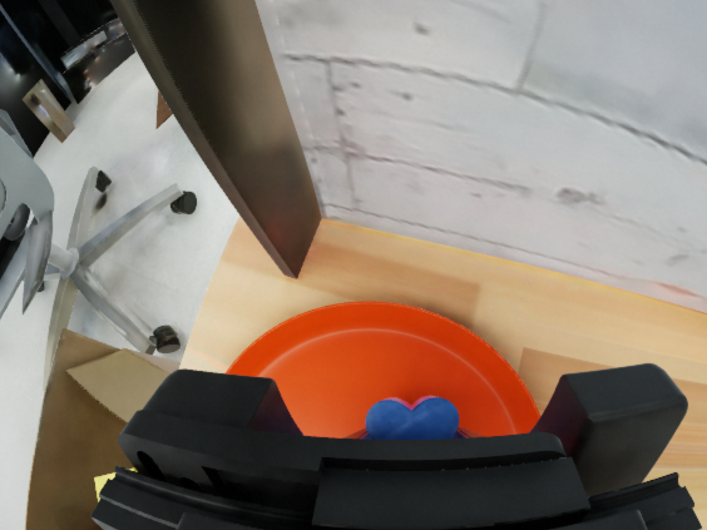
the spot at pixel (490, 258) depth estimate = 20.3 cm.
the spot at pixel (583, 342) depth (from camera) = 17.7 cm.
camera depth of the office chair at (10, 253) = 52.8 cm.
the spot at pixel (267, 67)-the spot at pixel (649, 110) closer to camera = The spot at pixel (649, 110).
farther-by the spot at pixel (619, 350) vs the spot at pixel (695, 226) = 6.1 cm.
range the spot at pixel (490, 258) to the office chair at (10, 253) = 87.6 cm.
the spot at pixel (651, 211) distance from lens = 11.7 cm.
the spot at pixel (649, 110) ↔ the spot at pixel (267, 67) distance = 13.4 cm.
